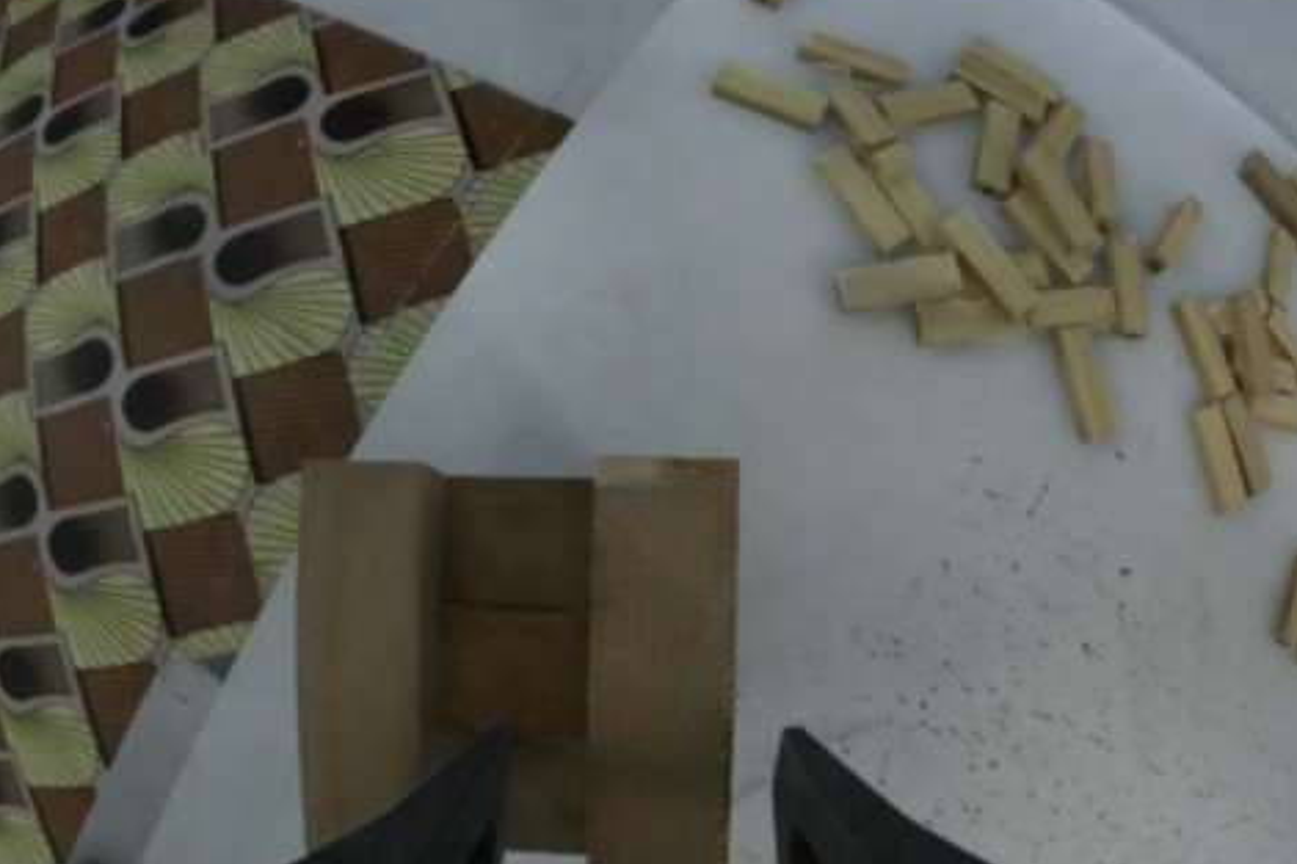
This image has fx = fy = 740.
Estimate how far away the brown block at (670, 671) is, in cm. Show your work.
True size ≈ 2.2 cm
Edge pixels: (590, 670), (736, 673)
Apparent size = √((736 - 590)² + (673 - 670)²) = 146 px
Depth = focal length · true size / apparent size = 740 · 2.2 / 146 = 11.2 cm
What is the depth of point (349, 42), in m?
0.936
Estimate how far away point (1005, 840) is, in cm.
24.6
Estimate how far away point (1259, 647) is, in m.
0.261
